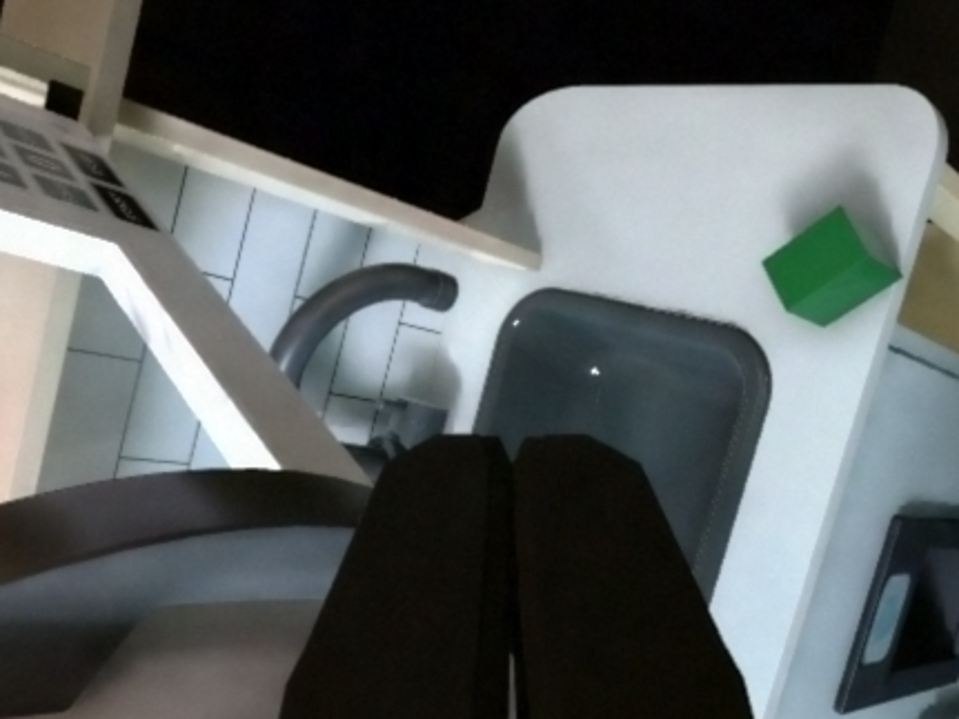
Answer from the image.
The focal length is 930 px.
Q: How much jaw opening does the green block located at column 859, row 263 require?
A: approximately 5.0 centimetres
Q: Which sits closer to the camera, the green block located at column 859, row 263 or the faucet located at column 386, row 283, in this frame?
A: the green block
